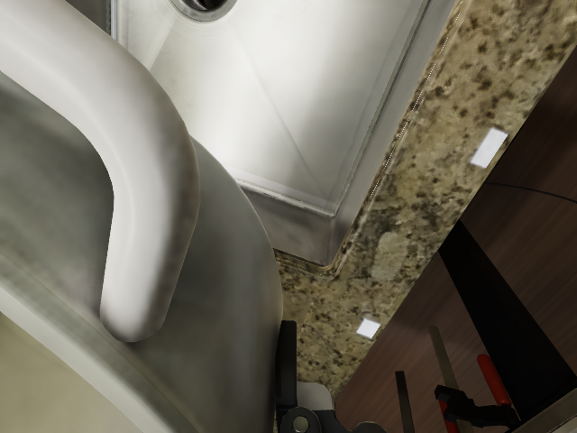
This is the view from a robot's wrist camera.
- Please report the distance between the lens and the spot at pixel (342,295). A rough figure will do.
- The distance from the camera to the spot at pixel (342,295) comes out to 34 cm.
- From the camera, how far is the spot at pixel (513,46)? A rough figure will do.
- The estimated depth of the spot at pixel (513,46) from the camera is 21 cm.
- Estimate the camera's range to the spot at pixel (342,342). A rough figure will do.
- The z-distance from the camera to the spot at pixel (342,342) is 37 cm.
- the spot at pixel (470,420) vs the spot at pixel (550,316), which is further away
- Measured from the camera, the farther of the spot at pixel (470,420) and the spot at pixel (550,316) is the spot at pixel (550,316).
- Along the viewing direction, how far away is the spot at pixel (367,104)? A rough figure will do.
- Along the camera's viewing axis, the spot at pixel (367,104) is 38 cm out.
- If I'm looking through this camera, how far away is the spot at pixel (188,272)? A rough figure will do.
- The distance from the camera to the spot at pixel (188,272) is 7 cm.
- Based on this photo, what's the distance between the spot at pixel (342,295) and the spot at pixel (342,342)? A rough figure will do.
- In the real scene, the spot at pixel (342,295) and the spot at pixel (342,342) are separated by 8 cm, point to point.
